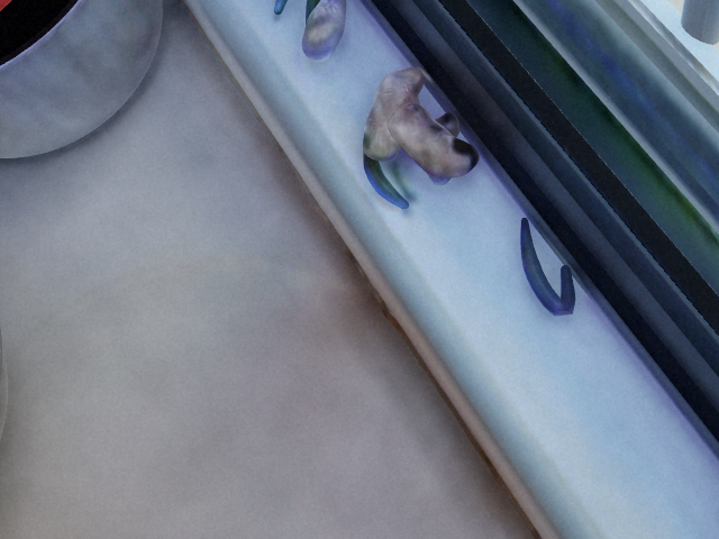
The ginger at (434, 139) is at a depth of 0.450m.
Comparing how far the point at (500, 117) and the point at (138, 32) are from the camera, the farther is the point at (138, 32).
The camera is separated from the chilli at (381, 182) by 0.467m.
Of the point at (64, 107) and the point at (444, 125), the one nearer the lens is the point at (444, 125).
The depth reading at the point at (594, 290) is 0.416m.
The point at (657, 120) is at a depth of 0.408m.
